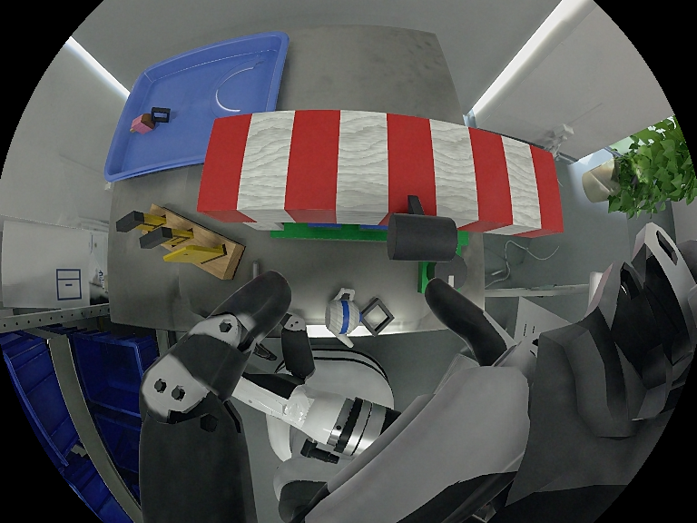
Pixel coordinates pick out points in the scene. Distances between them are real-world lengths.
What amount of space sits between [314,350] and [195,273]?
731 millimetres

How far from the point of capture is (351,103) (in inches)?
11.91

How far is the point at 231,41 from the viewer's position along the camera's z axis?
26.8 centimetres

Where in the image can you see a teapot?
(340, 317)

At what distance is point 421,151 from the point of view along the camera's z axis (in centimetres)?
13.1

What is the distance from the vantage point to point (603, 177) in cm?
91.8

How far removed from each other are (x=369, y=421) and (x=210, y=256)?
0.748 feet

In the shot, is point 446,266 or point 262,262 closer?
point 446,266

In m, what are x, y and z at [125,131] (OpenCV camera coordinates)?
(-0.406, -0.237, 0.272)

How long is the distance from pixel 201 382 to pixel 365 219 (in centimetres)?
12.5

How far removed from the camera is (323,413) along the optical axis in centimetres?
18.3

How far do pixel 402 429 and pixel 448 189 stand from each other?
0.130m

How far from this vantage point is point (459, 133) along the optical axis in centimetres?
13.3

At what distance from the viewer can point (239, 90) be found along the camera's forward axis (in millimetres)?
295

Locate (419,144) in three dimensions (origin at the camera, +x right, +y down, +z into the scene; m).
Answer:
(0.042, -0.069, 0.131)

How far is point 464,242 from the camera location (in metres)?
0.285

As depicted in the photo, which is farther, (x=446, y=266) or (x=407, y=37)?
(x=407, y=37)

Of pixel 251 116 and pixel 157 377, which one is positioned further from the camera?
pixel 251 116
